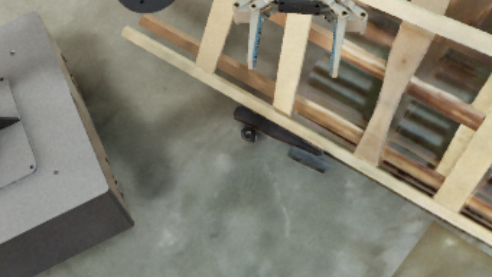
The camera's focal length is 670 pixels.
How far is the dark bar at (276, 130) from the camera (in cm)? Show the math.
True size ≈ 23.2 cm
Edges: (235, 110), (321, 153)
Apparent size = √((321 - 235)² + (153 - 110)²) = 96 px
Depth = focal length × true size / apparent size = 670 × 23.2 / 96 = 161.9 cm
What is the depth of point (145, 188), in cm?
162.9
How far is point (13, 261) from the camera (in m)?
1.40
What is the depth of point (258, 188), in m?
1.58
